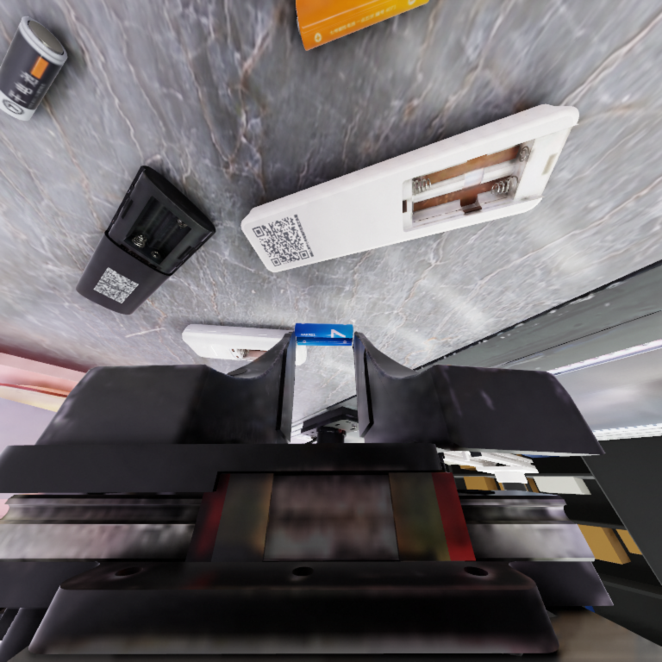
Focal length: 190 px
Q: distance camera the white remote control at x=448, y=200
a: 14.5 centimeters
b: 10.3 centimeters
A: b: 10.3 centimeters
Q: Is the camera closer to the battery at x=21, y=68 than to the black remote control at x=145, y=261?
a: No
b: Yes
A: b: Yes
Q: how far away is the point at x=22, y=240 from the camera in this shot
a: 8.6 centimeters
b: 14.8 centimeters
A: b: 14.8 centimeters
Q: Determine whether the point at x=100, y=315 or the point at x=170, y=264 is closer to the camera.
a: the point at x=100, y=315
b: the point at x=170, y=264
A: b: the point at x=170, y=264
